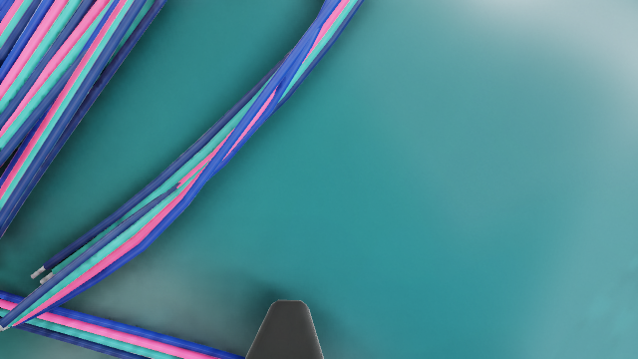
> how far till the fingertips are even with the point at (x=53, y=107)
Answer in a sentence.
The remaining forward travel before the fingers are even with the point at (x=53, y=107) is 10 millimeters.
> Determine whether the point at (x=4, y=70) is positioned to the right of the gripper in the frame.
No.
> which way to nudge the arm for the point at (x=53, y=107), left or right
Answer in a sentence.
With respect to the fingers, the point at (x=53, y=107) is located on the left.
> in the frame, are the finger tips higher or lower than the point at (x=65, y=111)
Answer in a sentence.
In the frame, the finger tips appear lower than the point at (x=65, y=111).
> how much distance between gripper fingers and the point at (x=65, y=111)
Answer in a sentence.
The point at (x=65, y=111) is located 44 millimeters from the end effector's fingertips.
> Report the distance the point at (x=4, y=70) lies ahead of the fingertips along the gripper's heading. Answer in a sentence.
Measured along the approach axis, the fingertips are short of the point at (x=4, y=70) by 13 millimeters.
